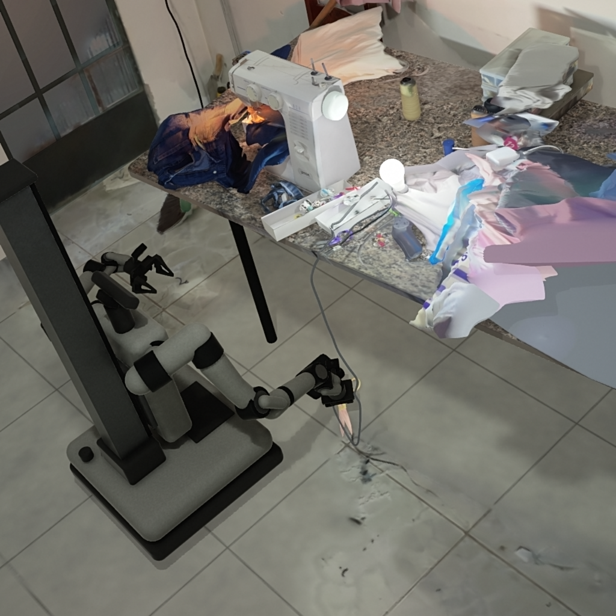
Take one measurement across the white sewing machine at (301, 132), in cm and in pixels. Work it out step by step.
Actual span ≈ 36.7 cm
Endpoints: (276, 56), (320, 190)
Apparent span = √((320 − 276)² + (190 − 56)²) = 141 px
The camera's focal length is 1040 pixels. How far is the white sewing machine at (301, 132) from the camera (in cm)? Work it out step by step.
Distance from the camera = focal length × actual span / apparent span = 1040 × 36.7 / 141 = 270.7 cm
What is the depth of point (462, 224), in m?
2.429
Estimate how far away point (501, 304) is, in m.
2.214
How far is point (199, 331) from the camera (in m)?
2.695
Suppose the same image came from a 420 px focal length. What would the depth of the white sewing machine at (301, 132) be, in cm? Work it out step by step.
Distance from the camera = focal length × actual span / apparent span = 420 × 36.7 / 141 = 109.3 cm
